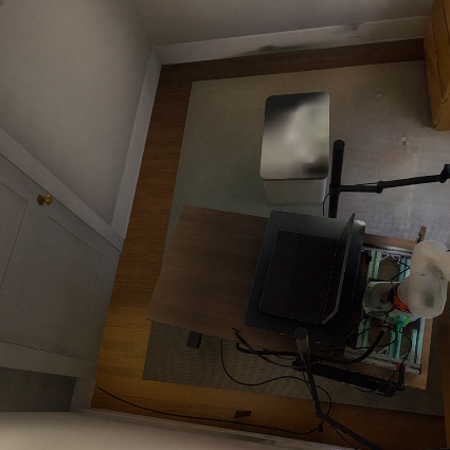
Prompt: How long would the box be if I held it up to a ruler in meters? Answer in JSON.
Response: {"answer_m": 0.71}

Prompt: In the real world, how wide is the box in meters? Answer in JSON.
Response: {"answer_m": 0.42}

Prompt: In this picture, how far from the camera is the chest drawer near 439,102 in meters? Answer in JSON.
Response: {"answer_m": 2.47}

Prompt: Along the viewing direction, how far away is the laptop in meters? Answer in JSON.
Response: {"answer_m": 1.49}

